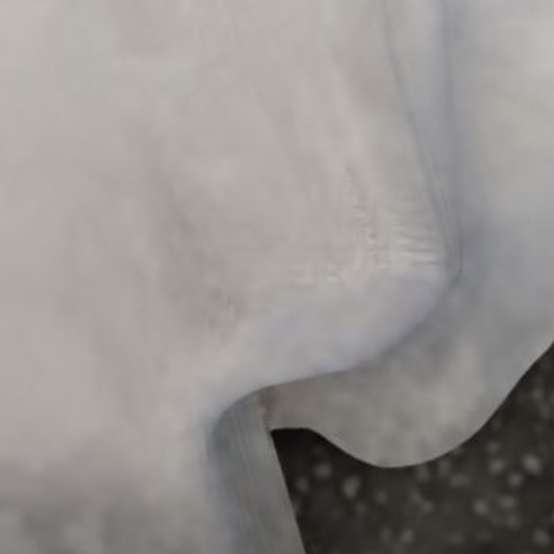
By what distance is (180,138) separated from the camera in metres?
0.11

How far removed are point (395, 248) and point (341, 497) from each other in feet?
0.20

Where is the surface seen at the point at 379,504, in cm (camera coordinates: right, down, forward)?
(1.2, 2.7, 15.9)

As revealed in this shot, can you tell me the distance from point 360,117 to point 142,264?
2.2 cm

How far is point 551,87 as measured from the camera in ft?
0.50

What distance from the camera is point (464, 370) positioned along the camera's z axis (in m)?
0.14

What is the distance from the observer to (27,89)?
0.396 feet

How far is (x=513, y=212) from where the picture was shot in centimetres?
14.0

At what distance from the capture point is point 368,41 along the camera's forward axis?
11.9 centimetres

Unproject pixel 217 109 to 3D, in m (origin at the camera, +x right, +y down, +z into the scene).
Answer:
(-0.005, -0.014, 0.112)

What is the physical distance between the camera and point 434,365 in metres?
0.14

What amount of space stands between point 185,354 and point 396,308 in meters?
0.02

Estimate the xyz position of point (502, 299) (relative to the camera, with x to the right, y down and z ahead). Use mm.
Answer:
(23, 2, 139)

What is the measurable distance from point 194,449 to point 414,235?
24 mm

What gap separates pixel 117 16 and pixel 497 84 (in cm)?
4.8

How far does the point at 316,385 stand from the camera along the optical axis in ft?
0.47

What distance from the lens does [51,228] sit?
4.56 inches
